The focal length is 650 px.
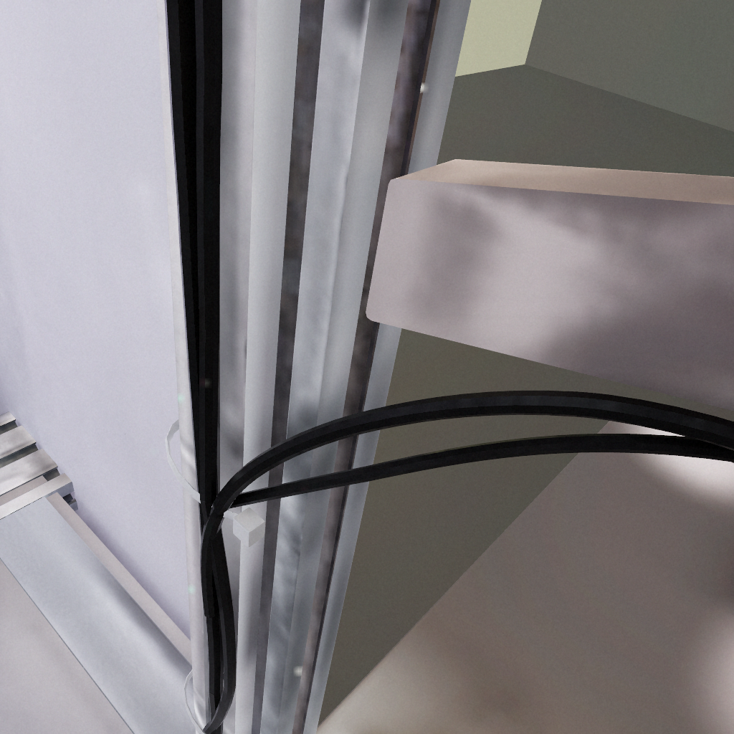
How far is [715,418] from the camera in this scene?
111 mm

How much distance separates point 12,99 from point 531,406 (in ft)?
0.829

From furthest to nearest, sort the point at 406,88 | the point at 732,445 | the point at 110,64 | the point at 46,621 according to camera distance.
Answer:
the point at 46,621, the point at 110,64, the point at 406,88, the point at 732,445

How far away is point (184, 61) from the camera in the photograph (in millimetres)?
115

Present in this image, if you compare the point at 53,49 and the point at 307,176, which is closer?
the point at 307,176

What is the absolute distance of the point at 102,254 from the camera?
263 millimetres

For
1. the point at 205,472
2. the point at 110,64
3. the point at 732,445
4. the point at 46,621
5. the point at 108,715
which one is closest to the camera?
the point at 732,445

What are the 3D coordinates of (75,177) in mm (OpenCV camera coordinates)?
(-113, -74, 253)

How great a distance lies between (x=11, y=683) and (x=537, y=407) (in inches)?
13.20

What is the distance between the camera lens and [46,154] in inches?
10.32

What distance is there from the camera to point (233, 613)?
0.215 meters

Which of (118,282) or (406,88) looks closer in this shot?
(406,88)

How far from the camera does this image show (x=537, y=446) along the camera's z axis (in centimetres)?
12.9

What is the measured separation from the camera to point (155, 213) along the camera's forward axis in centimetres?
22.2

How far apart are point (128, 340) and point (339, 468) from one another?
0.431ft

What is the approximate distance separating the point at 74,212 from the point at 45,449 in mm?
240

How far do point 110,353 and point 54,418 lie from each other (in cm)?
13.4

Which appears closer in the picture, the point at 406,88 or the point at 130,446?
the point at 406,88

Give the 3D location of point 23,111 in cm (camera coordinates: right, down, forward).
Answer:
(-13.8, -10.3, 26.1)

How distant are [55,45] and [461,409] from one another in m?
0.197

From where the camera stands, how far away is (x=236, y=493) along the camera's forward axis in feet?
0.568

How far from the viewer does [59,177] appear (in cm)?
26.3

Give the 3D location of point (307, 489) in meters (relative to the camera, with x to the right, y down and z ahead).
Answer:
(-0.015, 0.031, 0.162)
